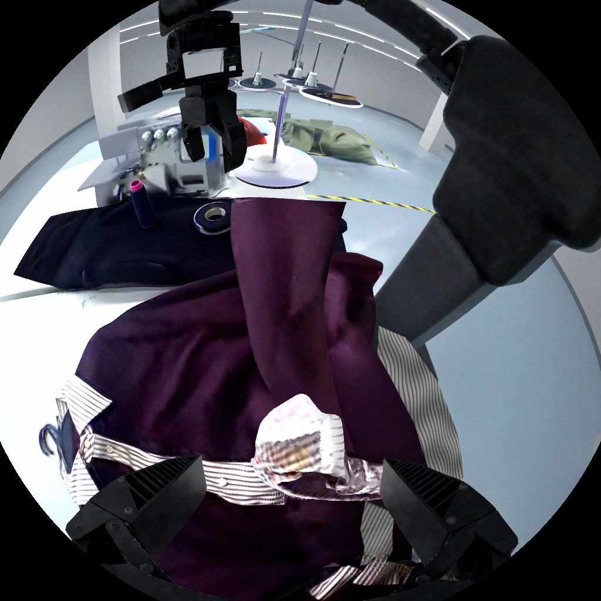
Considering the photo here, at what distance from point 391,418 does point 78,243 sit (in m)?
0.704

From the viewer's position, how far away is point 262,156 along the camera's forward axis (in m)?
0.436

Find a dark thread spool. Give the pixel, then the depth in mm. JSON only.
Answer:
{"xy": [142, 207], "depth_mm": 334}

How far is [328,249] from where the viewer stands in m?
0.267

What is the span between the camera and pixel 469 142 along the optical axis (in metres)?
0.224

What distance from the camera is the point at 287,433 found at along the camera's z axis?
0.532 ft

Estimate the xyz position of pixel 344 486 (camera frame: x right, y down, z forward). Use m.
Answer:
(0.043, 0.183, 0.169)

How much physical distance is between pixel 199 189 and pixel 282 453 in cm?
57.4

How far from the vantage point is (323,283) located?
0.269 metres

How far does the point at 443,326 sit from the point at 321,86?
65.7 cm

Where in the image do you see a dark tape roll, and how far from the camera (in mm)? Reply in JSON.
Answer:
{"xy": [202, 227], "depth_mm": 381}

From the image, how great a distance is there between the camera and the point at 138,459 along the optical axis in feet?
0.625

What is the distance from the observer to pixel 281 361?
255 mm

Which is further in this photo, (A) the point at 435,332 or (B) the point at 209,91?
(A) the point at 435,332

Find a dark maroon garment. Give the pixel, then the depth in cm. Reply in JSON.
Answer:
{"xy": [272, 253], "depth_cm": 26.4}

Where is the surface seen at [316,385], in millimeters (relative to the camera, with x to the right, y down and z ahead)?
(19, 98, 250)

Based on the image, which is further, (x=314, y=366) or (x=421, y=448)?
(x=421, y=448)

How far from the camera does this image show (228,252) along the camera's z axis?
1.283 ft

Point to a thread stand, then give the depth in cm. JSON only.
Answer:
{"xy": [307, 90], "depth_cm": 32.1}

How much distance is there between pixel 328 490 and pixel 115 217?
63.2 centimetres
